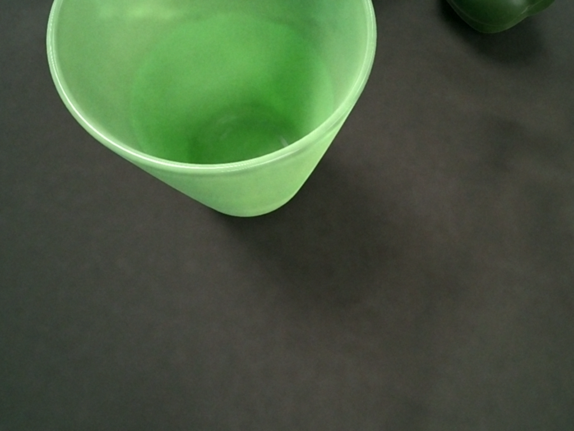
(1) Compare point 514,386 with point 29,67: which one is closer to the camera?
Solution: point 514,386
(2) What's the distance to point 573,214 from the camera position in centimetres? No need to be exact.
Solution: 15
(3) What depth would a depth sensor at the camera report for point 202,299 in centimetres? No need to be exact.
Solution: 14
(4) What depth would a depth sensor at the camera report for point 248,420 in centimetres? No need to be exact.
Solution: 13
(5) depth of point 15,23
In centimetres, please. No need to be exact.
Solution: 17
